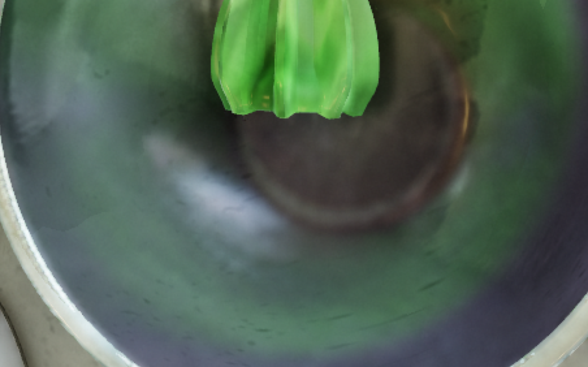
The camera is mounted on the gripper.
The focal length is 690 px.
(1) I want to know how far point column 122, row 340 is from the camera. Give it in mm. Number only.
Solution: 217
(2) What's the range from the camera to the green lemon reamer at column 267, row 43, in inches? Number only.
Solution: 8.9
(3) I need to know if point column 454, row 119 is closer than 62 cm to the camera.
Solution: yes
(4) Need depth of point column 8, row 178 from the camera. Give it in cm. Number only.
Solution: 21.6
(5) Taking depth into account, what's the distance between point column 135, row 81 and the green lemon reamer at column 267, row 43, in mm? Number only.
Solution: 60
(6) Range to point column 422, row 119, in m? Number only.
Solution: 0.256
